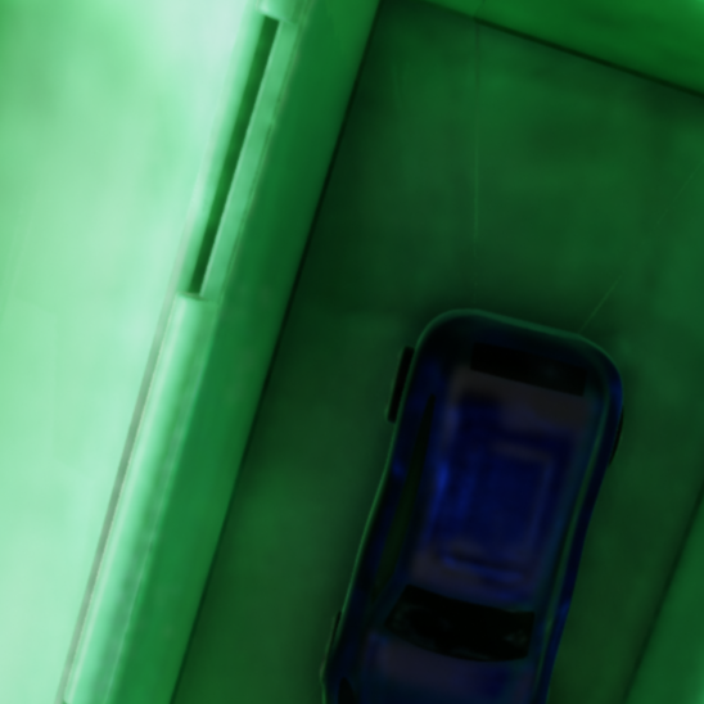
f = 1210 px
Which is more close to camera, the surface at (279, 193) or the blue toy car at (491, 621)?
surface at (279, 193)
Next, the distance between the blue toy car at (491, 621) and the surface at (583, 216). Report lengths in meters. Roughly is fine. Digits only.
0.06
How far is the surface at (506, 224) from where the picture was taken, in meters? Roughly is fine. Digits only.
0.17
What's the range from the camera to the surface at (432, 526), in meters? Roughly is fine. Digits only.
0.16
